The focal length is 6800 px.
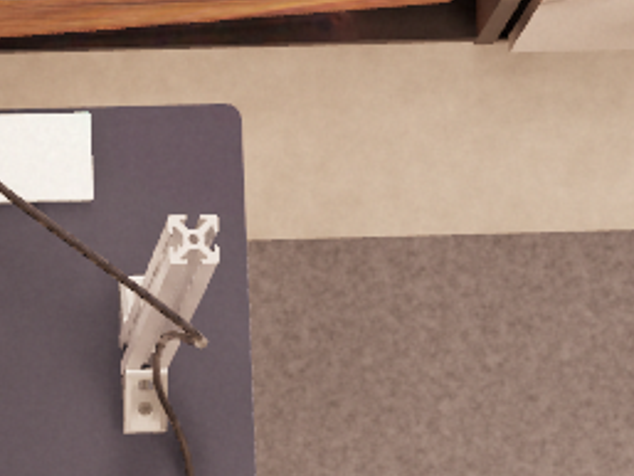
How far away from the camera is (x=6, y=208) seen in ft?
10.17

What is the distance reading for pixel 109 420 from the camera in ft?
10.14

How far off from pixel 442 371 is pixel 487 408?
0.03 m

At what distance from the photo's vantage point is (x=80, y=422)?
10.133ft

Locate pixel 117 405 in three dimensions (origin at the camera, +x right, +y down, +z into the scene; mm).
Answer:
(-91, 76, 3091)

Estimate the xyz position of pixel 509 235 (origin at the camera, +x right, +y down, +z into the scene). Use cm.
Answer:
(10.3, -0.1, 365.1)

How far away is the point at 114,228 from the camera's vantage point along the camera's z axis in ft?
10.18

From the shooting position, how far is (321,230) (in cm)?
364.4

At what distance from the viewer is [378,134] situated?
11.992ft

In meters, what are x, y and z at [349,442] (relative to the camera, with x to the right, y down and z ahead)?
(0.017, 0.109, 3.626)

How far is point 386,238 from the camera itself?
364.5 centimetres

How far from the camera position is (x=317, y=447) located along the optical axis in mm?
3624

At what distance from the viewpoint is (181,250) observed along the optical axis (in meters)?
2.76
